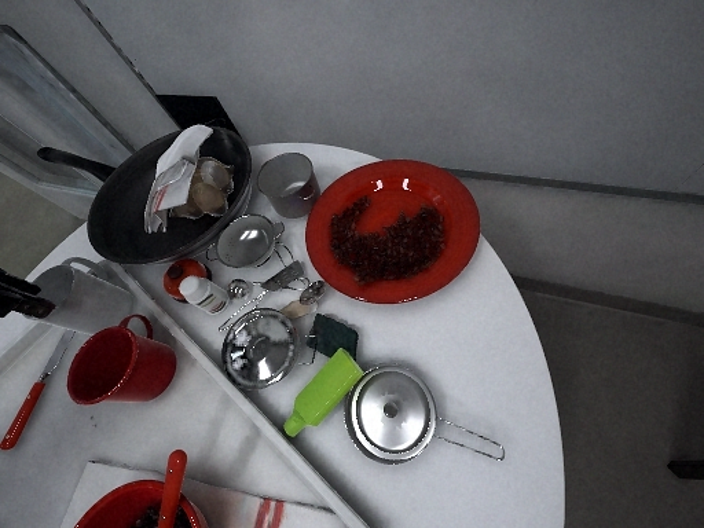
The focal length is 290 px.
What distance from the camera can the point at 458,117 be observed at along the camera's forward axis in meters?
0.578

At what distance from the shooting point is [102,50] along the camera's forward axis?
735mm

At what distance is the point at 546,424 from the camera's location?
0.316 m

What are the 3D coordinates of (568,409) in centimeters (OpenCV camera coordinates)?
(66.6, 44.6, 90.7)

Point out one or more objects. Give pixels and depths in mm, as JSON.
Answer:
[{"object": "green bottle", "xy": [334, 389], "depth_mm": 337}, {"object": "metal bowl", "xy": [248, 231], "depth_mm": 499}, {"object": "red mug", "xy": [103, 369], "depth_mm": 395}, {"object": "red plate", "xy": [380, 178], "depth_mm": 500}]

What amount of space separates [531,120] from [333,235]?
42.4 centimetres

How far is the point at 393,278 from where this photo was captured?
412 millimetres

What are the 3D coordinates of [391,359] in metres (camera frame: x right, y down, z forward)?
(0.050, 0.122, 0.376)

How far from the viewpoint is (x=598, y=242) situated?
0.761 metres

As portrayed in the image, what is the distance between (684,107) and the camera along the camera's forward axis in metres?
0.447

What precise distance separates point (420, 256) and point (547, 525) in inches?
12.27

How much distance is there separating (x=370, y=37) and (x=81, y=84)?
0.933m

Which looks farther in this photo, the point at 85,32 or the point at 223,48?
the point at 85,32

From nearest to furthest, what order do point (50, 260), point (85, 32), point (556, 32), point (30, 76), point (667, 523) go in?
point (556, 32), point (50, 260), point (85, 32), point (667, 523), point (30, 76)

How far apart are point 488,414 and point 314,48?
2.138 ft

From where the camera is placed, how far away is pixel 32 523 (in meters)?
0.361

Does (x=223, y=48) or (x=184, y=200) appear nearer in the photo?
(x=184, y=200)

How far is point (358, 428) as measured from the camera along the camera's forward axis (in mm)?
323
